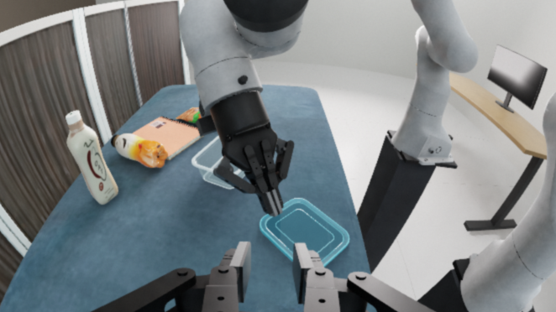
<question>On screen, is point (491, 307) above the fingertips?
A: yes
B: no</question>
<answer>B</answer>
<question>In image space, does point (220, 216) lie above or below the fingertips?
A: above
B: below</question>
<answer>A</answer>
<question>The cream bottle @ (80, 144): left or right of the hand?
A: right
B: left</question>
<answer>B</answer>
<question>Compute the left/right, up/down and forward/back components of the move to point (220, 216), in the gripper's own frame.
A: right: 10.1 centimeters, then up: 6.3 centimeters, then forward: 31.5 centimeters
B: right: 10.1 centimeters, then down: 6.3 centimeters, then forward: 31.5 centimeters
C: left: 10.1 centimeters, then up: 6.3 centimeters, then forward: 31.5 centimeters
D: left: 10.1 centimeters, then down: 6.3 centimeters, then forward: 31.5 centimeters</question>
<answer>D</answer>
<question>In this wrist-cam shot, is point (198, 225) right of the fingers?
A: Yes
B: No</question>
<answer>B</answer>
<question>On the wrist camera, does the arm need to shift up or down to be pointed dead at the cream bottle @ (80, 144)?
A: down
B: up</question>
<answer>B</answer>
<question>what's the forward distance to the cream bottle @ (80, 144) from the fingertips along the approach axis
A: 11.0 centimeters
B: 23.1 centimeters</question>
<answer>B</answer>
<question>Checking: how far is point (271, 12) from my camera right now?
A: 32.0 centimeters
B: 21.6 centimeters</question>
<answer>B</answer>
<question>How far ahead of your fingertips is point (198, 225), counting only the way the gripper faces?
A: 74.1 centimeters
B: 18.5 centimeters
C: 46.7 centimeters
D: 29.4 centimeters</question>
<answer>D</answer>
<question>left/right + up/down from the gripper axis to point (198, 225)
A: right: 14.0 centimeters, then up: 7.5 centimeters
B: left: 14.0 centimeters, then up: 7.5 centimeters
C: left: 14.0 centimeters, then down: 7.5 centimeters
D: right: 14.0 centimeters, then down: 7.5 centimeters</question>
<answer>C</answer>
